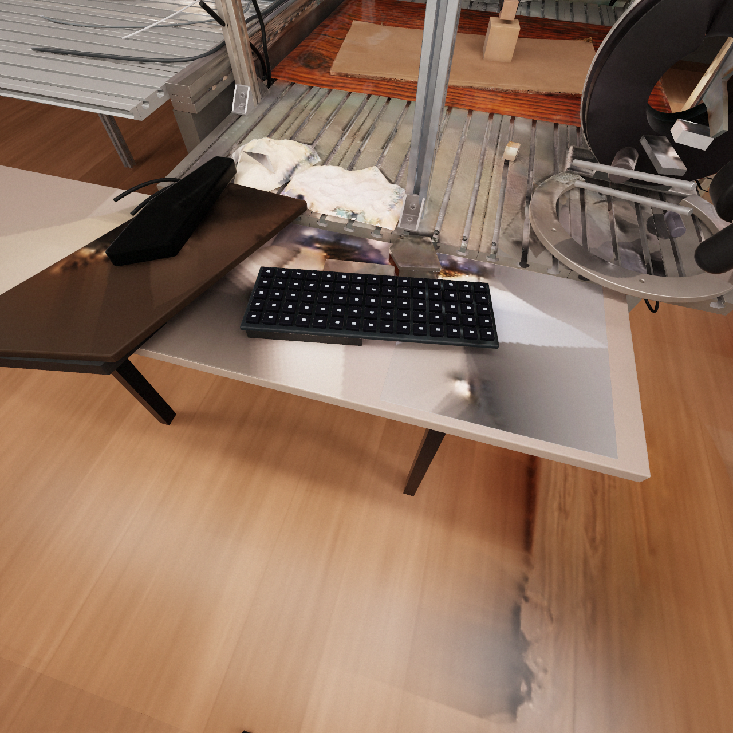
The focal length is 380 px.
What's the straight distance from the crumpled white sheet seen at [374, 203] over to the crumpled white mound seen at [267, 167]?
Roughly 168 mm.
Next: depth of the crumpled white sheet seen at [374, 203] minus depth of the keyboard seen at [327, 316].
Roughly 123 mm.
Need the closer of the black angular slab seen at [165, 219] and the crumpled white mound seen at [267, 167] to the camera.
The black angular slab.
